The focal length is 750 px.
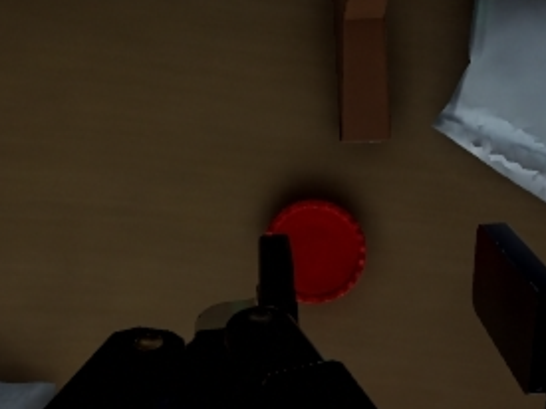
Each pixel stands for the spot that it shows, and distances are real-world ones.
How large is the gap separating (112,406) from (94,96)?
0.500ft

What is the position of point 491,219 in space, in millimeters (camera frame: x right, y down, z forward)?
(70, 5, 240)

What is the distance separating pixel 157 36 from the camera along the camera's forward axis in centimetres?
23.8

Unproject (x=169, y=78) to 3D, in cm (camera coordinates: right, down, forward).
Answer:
(-3.3, -4.0, 23.9)

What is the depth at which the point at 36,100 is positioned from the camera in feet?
0.784

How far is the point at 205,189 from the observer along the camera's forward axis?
0.240m

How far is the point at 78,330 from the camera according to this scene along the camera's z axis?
0.790ft

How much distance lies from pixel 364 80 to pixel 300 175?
0.120ft

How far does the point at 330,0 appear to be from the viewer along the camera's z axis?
0.238 m

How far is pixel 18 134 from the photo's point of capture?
0.785 ft

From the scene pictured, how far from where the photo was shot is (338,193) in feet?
0.786

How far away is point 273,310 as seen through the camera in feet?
0.419

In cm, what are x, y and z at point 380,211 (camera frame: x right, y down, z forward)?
(3.4, 0.2, 24.0)

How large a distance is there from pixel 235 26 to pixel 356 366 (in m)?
0.115

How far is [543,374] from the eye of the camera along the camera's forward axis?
0.139 m
